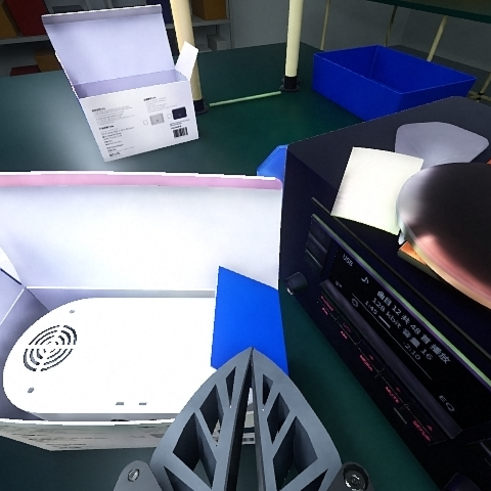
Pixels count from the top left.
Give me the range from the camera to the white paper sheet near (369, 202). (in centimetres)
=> Estimated at 15.3 centimetres.
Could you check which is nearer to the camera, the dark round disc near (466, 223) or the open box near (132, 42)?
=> The dark round disc is closer to the camera.
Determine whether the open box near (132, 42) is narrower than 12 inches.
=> yes
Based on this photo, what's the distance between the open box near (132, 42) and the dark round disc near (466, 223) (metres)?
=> That's roughly 0.550 metres.
